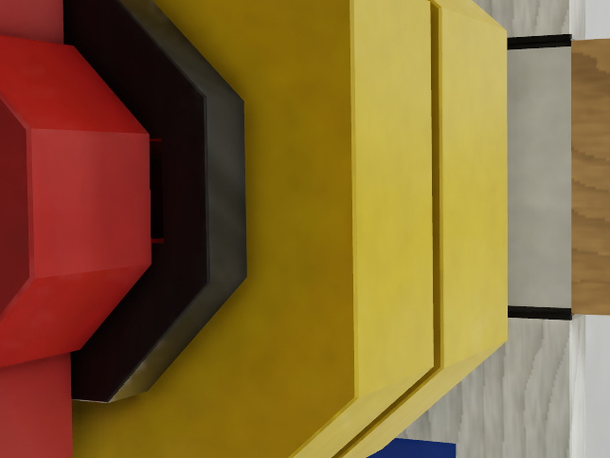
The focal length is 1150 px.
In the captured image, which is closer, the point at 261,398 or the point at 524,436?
the point at 261,398

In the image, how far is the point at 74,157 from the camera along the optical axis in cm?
10.1

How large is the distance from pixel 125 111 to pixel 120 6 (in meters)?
0.010

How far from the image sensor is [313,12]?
0.361ft

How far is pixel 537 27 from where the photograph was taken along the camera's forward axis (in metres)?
0.185

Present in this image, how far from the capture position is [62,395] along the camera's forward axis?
115 mm

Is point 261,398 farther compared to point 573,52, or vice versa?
point 573,52

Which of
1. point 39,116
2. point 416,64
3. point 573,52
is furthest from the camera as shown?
point 573,52

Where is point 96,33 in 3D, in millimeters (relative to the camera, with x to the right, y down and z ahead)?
(-20, -19, 114)

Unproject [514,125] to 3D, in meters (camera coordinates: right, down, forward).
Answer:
(0.034, -0.017, 0.188)

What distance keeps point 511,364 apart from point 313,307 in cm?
8.7

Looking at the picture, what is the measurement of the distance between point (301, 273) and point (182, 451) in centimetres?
2.4

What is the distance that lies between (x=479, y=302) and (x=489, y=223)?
1.0 centimetres

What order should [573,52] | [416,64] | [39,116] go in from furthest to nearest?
[573,52] → [416,64] → [39,116]

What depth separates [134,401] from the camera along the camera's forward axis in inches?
4.81

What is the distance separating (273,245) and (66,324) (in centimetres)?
2.1

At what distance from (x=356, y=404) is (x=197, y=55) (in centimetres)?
3.8

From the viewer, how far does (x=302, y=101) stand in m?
0.111

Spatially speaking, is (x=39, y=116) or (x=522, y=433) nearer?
(x=39, y=116)

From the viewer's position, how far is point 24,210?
0.317 feet

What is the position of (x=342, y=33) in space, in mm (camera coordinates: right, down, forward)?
(4, -18, 109)

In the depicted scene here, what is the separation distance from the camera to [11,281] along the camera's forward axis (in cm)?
9.8

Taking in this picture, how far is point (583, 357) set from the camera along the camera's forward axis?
19.3cm
